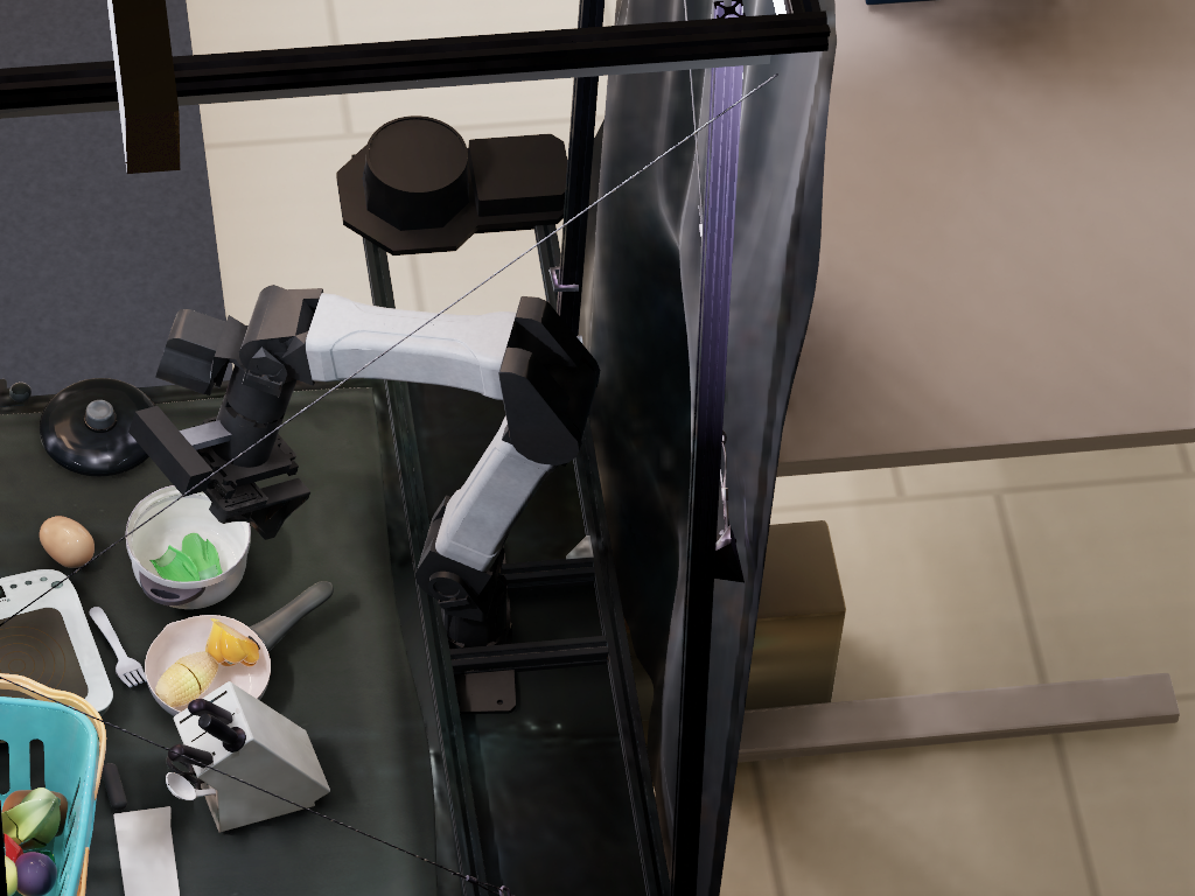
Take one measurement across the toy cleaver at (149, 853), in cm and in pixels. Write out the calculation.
True size ~ 5.0 cm
Endpoints: (119, 856), (173, 851)
Size in pixels = sqrt((173 - 119)**2 + (856 - 851)**2) = 54 px
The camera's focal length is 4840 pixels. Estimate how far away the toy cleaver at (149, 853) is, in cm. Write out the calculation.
Depth = focal length * true size / size in pixels = 4840 * 5.0 / 54 = 448.1 cm
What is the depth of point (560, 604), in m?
4.597
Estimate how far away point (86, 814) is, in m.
4.266
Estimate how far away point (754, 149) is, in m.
3.682
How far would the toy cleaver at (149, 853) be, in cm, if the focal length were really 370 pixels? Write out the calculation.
Depth = focal length * true size / size in pixels = 370 * 5.0 / 54 = 34.3 cm
